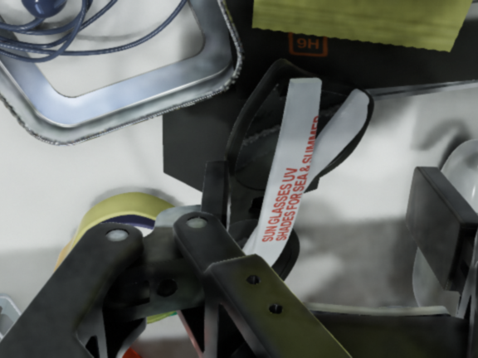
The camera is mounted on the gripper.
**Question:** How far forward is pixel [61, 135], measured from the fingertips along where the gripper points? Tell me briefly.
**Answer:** I'd say 20 millimeters.

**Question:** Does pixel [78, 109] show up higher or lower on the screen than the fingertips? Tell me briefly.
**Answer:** Pixel [78, 109] is higher in the picture.

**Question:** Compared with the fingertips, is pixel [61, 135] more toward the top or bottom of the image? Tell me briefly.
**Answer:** Pixel [61, 135] is nearer the top of the image than the fingertips.

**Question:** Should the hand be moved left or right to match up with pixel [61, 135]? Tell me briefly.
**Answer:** left

